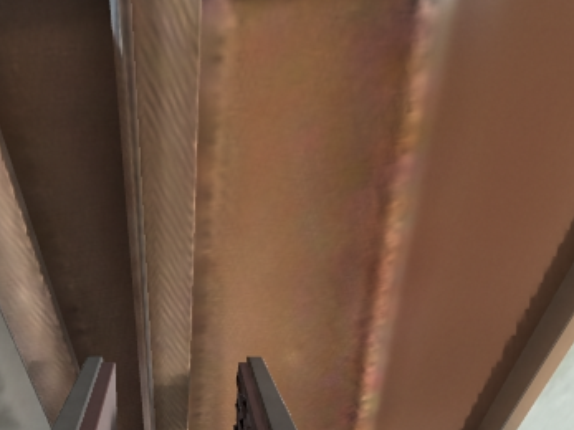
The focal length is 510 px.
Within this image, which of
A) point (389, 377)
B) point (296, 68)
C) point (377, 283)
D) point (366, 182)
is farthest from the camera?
point (389, 377)

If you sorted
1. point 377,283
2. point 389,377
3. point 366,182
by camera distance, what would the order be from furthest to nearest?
point 389,377 → point 377,283 → point 366,182

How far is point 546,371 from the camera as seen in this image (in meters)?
0.179

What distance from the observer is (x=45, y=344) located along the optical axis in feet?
0.363

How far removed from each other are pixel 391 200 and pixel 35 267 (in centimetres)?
7.8

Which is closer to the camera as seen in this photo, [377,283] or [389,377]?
[377,283]

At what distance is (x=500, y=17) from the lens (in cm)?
10.4

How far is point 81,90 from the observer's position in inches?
3.58

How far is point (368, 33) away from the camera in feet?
0.307

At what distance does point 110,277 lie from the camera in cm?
11.7

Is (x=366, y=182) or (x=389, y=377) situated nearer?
(x=366, y=182)

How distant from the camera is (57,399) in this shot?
12.2 cm

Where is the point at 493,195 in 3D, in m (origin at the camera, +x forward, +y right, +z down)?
(0.132, 0.046, -0.004)

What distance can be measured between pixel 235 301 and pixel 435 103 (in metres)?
0.058

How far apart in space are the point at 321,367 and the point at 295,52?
89 mm

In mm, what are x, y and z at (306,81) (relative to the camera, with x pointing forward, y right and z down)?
(94, 3, -23)

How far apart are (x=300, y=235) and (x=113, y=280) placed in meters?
0.046

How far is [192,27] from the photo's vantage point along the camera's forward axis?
72 millimetres

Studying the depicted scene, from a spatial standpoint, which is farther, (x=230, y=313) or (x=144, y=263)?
(x=230, y=313)

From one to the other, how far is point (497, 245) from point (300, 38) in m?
0.083

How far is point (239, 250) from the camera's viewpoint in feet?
0.356

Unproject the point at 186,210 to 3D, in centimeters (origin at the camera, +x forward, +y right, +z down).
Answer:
(8.9, -1.8, -0.1)

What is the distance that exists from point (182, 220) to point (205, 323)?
0.119 feet
